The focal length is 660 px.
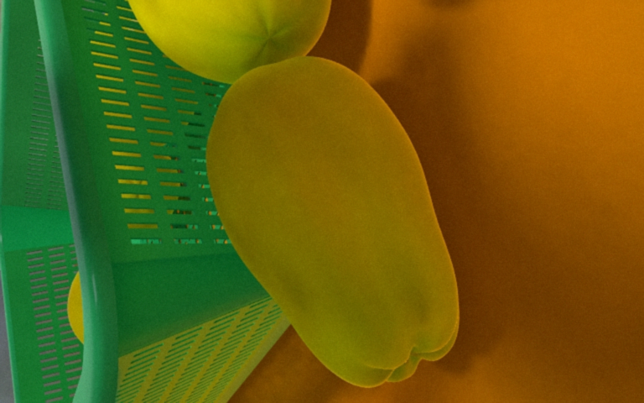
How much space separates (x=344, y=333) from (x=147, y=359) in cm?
9.3

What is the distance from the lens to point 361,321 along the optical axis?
0.170m

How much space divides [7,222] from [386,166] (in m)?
0.427

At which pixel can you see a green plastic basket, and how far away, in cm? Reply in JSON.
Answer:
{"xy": [210, 328], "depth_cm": 24.5}

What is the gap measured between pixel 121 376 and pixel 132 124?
9.0 cm

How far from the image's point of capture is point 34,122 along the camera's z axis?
43.7cm

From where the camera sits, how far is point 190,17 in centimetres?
21.8

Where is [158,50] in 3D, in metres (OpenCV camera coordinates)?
(-0.068, -0.063, 0.275)

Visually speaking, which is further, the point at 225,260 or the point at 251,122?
the point at 225,260

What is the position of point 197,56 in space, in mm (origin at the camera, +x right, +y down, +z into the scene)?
(-43, -50, 228)

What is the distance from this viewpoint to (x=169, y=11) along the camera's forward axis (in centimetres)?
22.2

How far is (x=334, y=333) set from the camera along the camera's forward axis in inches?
6.89

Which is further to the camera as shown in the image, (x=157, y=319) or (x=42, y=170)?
(x=42, y=170)

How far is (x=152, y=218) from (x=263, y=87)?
2.49 inches

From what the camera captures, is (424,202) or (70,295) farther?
(70,295)

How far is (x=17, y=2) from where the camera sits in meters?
0.359

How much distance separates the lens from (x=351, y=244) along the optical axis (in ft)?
0.571

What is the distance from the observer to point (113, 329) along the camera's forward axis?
184 mm
